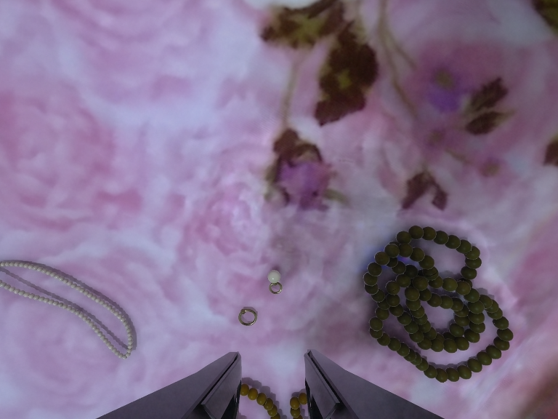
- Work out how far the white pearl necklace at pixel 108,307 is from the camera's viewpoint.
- 7.4 inches
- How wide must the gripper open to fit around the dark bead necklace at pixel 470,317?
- 2.7 inches
